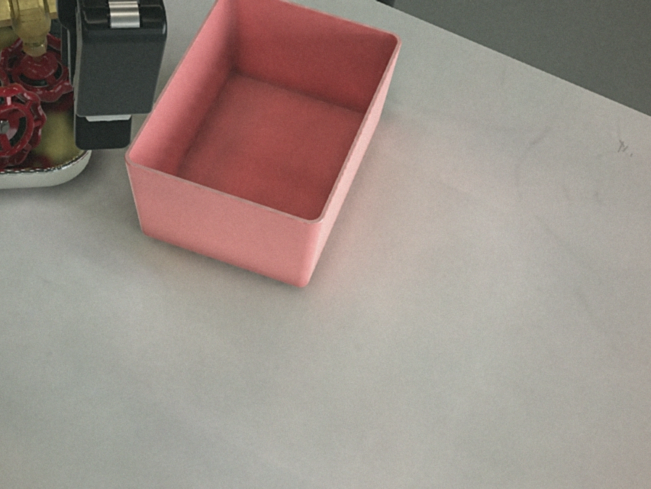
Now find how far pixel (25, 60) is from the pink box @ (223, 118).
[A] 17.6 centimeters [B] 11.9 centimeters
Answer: [B]
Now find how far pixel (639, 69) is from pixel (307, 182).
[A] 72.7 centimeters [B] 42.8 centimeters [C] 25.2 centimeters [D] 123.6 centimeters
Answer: [D]
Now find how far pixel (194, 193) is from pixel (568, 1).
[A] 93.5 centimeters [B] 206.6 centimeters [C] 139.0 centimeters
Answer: [C]
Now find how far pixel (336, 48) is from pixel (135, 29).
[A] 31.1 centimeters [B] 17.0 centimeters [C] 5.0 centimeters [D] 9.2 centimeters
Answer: [A]
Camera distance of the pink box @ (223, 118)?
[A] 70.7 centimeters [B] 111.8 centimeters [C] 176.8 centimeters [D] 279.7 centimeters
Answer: [A]
